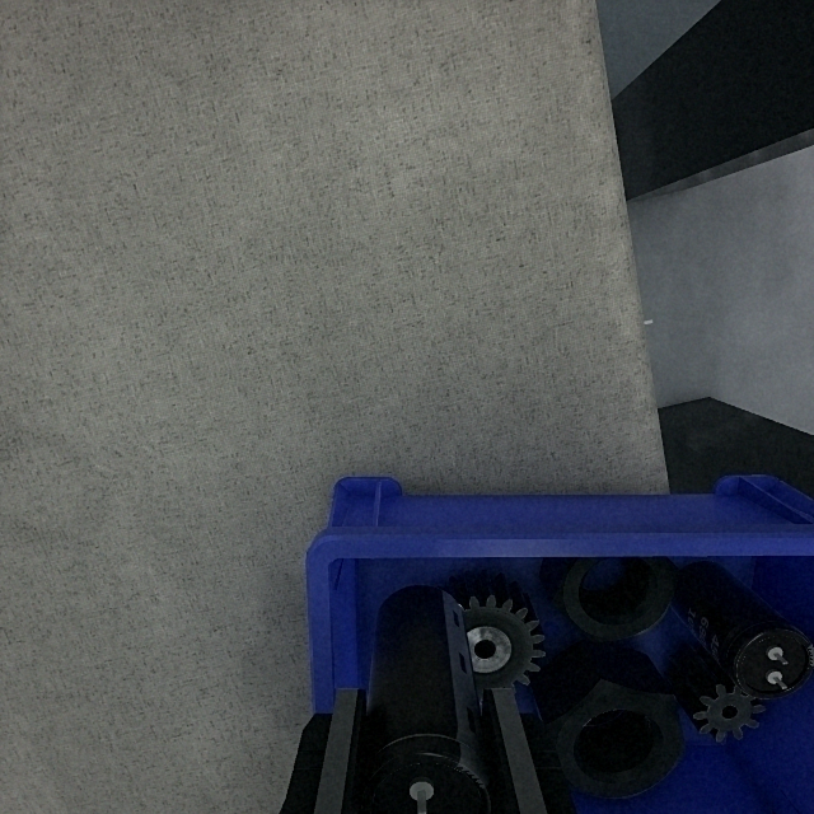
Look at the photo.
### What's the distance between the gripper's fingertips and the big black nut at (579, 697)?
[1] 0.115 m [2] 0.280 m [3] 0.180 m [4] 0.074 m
1

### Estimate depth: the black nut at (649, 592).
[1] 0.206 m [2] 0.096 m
1

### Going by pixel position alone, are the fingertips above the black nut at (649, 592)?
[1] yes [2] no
2

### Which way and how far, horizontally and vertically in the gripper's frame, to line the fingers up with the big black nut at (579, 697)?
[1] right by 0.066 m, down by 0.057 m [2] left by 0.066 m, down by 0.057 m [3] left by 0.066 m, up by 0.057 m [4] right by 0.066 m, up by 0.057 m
1

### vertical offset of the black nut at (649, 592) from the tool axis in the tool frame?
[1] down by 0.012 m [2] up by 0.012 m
1

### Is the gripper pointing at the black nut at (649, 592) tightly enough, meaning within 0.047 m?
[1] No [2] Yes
1

